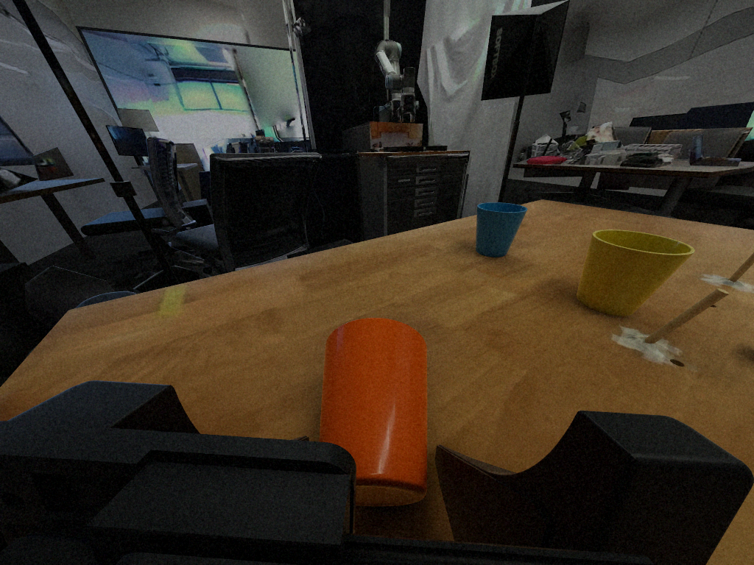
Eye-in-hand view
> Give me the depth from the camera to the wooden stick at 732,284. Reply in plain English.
Looks like 318mm.
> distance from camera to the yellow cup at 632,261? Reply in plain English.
232mm.
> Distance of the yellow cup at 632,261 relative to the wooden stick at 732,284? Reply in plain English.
About 246mm.
